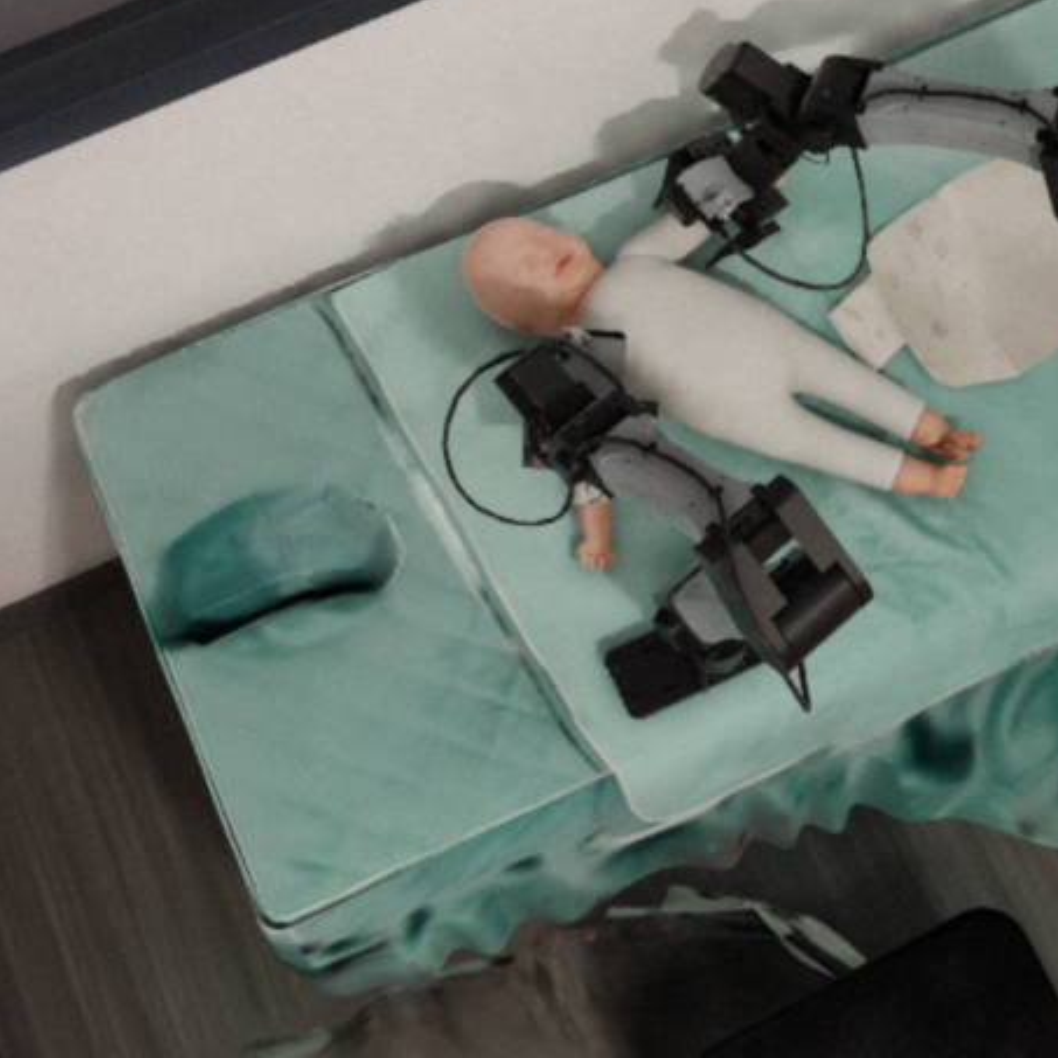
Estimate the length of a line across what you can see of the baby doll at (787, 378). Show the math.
Real size ≈ 51.3 cm
Edges: (504, 217), (964, 479)
Size in the image = √((964 - 504)² + (479 - 217)²) = 529 px
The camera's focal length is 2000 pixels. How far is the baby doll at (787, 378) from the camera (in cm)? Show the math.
Depth = focal length · real size / size in the image = 2000 · 51.3 / 529 = 194.0 cm
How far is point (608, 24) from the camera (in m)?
1.964
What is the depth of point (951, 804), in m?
2.093
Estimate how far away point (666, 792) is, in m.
1.911
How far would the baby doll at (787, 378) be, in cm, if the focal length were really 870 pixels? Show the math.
Depth = focal length · real size / size in the image = 870 · 51.3 / 529 = 84.4 cm
